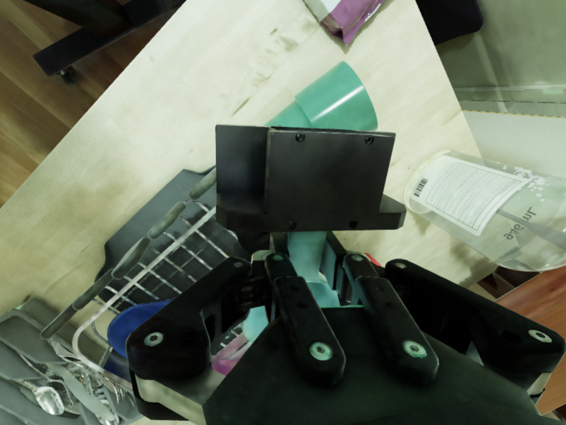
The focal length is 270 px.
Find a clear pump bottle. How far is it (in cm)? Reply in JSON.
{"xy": [547, 226], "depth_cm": 23.6}
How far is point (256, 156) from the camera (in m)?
0.142
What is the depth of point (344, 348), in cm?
7.8
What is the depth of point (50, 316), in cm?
42.3
